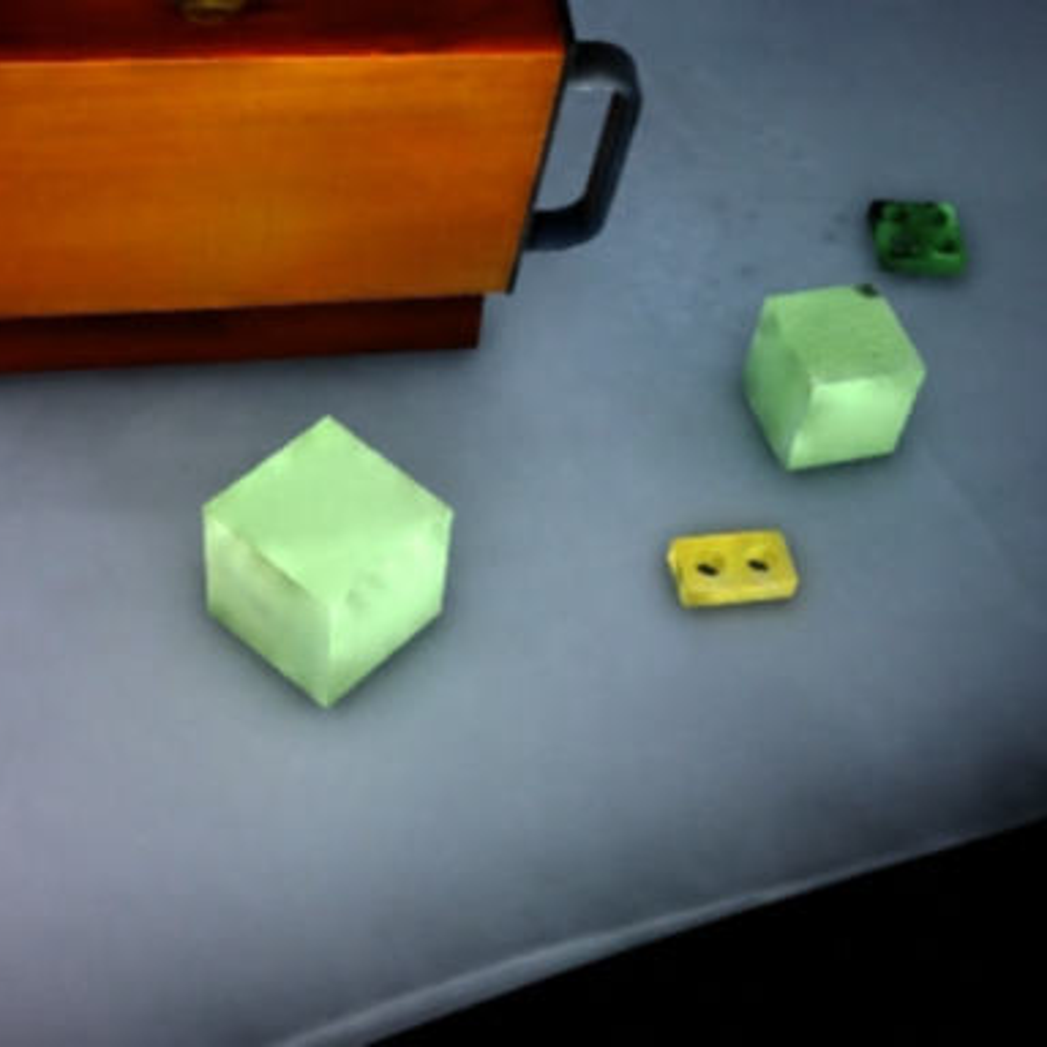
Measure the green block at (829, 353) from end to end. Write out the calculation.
True size ~ 7.1 cm
Endpoints: (819, 289), (847, 460)
Apparent size = sqrt((847 - 819)**2 + (460 - 289)**2) = 173 px
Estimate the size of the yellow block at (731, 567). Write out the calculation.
True size ~ 4.6 cm
Endpoints: (673, 573), (790, 562)
Apparent size = sqrt((790 - 673)**2 + (573 - 562)**2) = 118 px
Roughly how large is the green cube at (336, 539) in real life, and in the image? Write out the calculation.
True size ~ 8.3 cm
Endpoints: (249, 645), (396, 469)
Apparent size = sqrt((396 - 249)**2 + (645 - 469)**2) = 229 px
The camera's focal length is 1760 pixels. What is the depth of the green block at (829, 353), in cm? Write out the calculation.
Depth = focal length * true size / apparent size = 1760 * 7.1 / 173 = 72.2 cm
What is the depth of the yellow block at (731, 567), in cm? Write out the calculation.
Depth = focal length * true size / apparent size = 1760 * 4.6 / 118 = 68.6 cm
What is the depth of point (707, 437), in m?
0.723
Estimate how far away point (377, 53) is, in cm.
53.5
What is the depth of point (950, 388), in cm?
76.2
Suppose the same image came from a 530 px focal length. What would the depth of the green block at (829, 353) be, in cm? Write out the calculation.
Depth = focal length * true size / apparent size = 530 * 7.1 / 173 = 21.8 cm
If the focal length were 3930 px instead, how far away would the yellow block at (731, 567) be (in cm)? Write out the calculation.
Depth = focal length * true size / apparent size = 3930 * 4.6 / 118 = 153.2 cm
